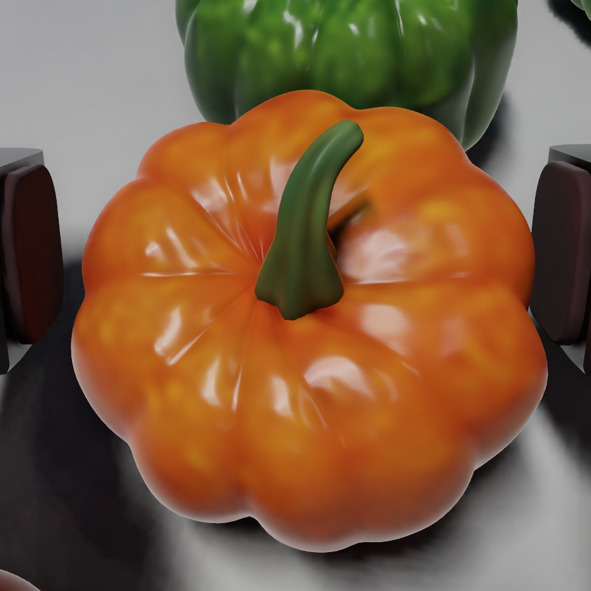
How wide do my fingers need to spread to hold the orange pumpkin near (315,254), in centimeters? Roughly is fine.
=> 7
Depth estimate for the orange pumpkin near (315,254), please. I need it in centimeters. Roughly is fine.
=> 10
